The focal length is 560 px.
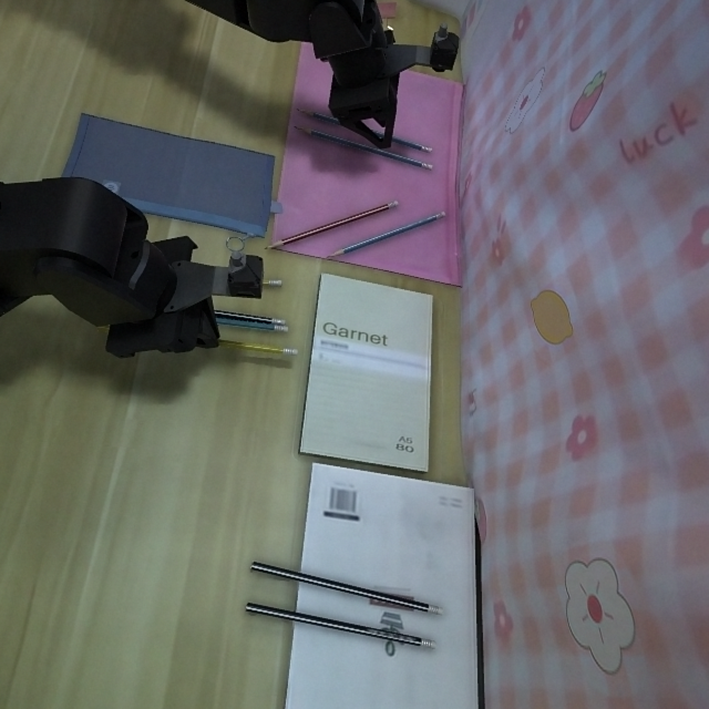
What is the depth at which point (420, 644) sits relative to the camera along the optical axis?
51.1 centimetres

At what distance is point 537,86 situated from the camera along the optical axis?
582 millimetres

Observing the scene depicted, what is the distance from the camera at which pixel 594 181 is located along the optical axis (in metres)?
0.445

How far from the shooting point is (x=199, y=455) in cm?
54.0

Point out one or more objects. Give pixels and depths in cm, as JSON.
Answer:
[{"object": "yellow pencil", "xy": [288, 351], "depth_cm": 56.6}, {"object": "teal pencil", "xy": [429, 166], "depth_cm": 74.6}, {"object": "blue pen pouch", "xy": [171, 173], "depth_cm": 64.2}, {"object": "pink document folder", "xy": [359, 185], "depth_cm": 71.1}, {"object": "cream notebook", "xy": [352, 353], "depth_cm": 60.8}, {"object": "white book", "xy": [353, 514], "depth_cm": 54.6}]

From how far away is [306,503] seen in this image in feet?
1.802

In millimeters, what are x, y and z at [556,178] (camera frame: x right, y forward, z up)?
(178, 494, 155)

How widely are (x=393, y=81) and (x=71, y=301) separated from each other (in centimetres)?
41.6

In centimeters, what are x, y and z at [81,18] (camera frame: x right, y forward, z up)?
(-34.0, 69.7, 41.9)

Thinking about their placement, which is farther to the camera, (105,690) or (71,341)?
(71,341)

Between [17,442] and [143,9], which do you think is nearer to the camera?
[17,442]

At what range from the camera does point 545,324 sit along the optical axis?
0.514 meters

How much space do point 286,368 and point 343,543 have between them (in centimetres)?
18.8

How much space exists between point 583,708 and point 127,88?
76.7 cm

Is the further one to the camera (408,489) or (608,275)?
(408,489)

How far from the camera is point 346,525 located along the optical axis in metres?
0.540

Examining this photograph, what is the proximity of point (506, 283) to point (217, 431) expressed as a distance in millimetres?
335

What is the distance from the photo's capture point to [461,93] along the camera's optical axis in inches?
32.39
